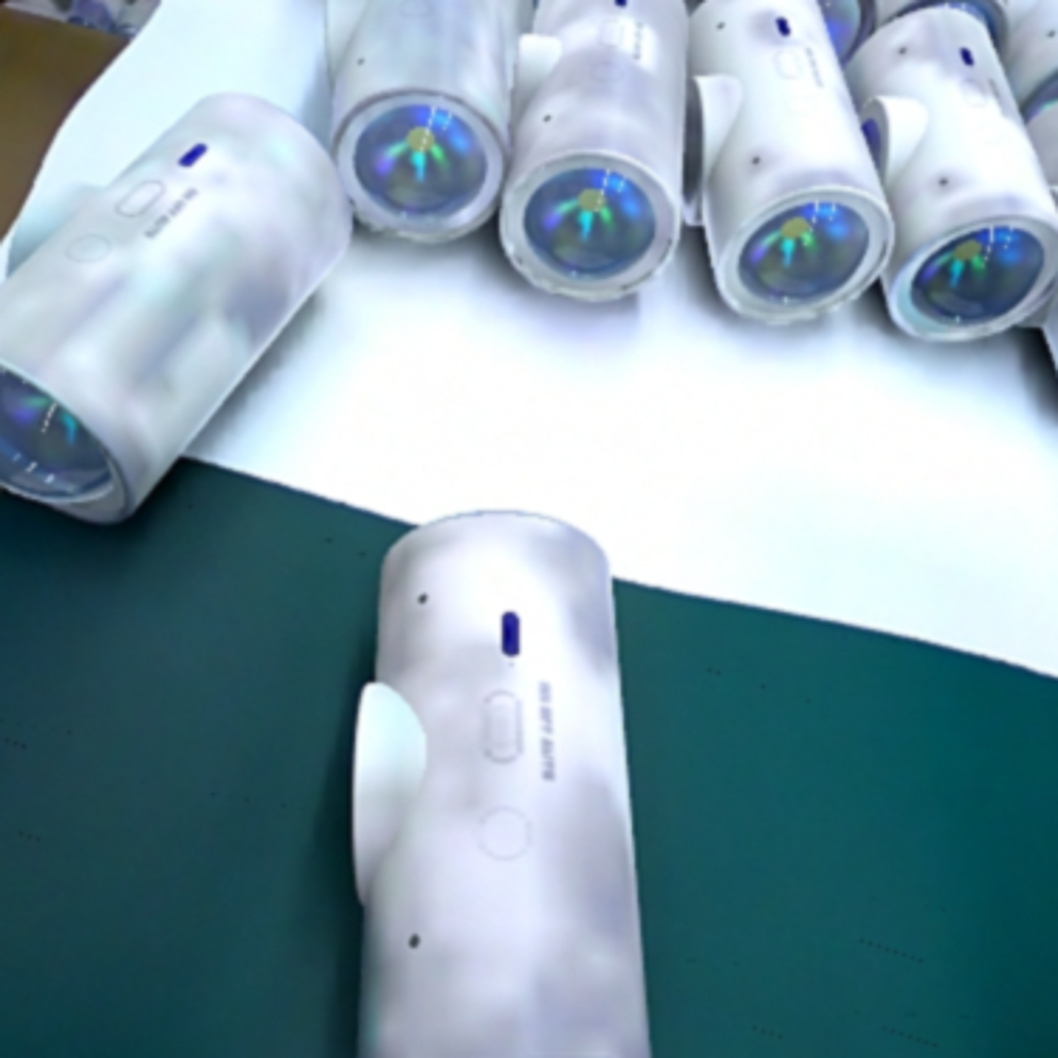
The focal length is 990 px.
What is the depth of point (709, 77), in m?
0.283
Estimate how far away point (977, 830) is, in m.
0.226
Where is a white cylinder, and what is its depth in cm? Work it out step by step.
Pixel: (503, 751)
Edges: (352, 827), (631, 823)
Apparent span = √((631 − 352)² + (827 − 823)²) = 279 px
Physical span ≈ 4.7 cm
Distance = focal length × physical span ÷ apparent span = 990 × 4.7 ÷ 279 = 16.7 cm
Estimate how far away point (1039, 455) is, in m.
0.289
